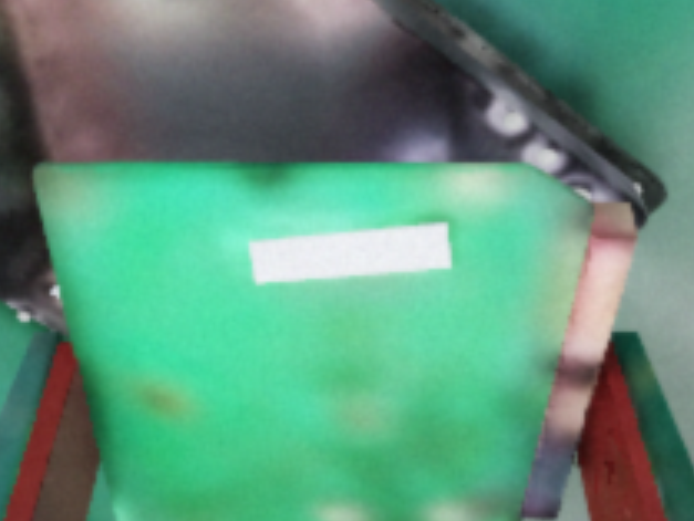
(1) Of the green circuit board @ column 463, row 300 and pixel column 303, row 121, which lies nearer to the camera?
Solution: The green circuit board @ column 463, row 300.
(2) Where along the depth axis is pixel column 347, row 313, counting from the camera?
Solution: 5.2 in.
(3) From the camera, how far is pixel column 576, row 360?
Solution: 5.3 in.
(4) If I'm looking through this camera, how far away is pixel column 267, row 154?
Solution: 7.8 in.
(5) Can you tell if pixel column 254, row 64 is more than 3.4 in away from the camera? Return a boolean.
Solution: True
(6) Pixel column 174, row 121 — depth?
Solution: 7.6 in.
